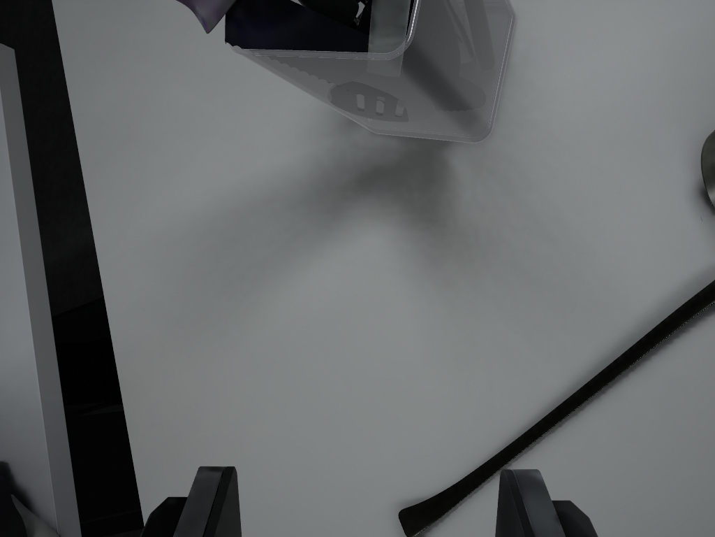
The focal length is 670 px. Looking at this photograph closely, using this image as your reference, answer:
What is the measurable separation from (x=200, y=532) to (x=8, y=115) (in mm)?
659

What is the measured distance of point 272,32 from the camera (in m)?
0.354

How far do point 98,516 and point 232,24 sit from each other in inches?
45.76

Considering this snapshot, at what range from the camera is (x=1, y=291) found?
61.8cm

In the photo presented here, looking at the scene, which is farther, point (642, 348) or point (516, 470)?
point (642, 348)

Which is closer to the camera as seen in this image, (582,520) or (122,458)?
(582,520)

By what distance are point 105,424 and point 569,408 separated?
1.076 m

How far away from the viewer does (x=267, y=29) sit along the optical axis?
1.154 feet

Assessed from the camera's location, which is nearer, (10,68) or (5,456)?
(5,456)

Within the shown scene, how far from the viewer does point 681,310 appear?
14.97 inches

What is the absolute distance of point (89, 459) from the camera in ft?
4.177

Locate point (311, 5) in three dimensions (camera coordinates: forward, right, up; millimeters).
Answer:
(379, -26, 149)

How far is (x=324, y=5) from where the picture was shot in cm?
38.2

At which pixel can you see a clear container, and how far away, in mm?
(431, 89), 346 mm

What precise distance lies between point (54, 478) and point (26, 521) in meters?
0.038

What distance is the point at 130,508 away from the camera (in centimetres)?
121.8

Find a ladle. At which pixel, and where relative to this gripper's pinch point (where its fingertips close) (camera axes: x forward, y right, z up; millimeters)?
[422,520], offset (308, 41, -119)

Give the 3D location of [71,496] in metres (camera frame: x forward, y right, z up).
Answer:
(0.580, -0.248, -0.198)

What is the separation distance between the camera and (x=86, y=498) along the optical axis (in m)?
1.265
